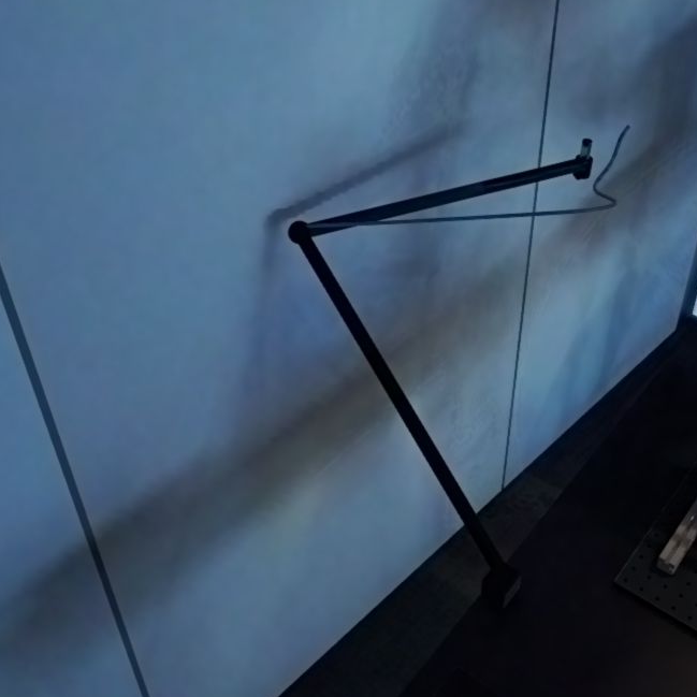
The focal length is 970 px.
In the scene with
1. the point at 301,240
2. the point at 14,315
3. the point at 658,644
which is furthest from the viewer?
the point at 301,240

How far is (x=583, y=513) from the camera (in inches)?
61.63

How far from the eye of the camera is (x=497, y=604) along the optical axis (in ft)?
4.714

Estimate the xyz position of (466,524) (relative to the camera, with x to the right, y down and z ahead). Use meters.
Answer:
(0.177, 0.263, 1.463)

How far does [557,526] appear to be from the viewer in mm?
1550

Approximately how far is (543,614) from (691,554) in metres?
0.252

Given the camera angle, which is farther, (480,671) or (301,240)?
(301,240)

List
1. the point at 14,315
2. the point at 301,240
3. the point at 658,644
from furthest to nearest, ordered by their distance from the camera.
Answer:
the point at 301,240, the point at 658,644, the point at 14,315

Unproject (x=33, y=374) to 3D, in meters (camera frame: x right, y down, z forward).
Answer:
(-0.448, 0.036, 1.387)

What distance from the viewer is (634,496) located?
1586 mm

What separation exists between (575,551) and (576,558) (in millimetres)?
14

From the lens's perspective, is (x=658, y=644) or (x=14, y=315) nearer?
(x=14, y=315)

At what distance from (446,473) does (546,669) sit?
307 mm

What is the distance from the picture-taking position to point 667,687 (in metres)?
1.351

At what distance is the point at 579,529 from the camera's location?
1.544m

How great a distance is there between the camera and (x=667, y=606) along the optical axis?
1427mm

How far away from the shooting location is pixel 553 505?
1.580 m

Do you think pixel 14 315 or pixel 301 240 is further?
pixel 301 240

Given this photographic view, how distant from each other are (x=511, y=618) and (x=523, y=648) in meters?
0.049

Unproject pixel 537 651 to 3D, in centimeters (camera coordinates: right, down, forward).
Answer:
(26.9, 43.0, 139.8)

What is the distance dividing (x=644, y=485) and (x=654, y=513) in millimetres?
56

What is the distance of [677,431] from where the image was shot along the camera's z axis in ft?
5.520

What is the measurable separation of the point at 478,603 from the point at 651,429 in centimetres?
47.1
